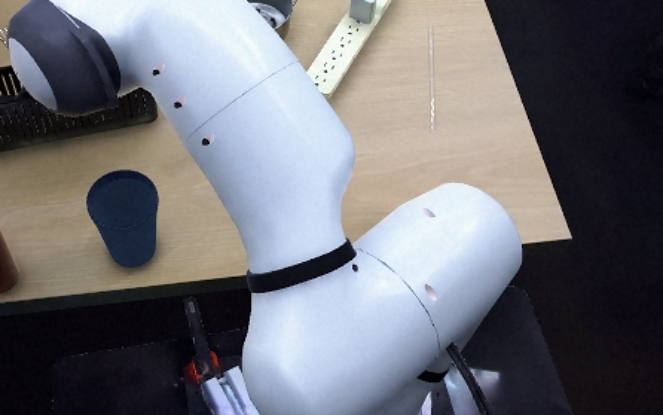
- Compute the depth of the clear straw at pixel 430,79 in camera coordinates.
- Roughly 1.35 m.
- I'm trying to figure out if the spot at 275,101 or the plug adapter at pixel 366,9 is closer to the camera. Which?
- The spot at 275,101.
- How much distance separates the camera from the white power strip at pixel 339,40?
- Roughly 1.35 m.
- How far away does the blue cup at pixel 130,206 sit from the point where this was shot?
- Roughly 1.14 m.
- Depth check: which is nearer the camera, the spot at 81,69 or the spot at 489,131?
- The spot at 81,69.
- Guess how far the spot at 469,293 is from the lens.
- Roughly 0.67 m.
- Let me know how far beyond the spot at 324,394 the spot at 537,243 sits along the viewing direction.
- Roughly 0.60 m.
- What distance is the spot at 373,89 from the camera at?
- Roughly 1.34 m.
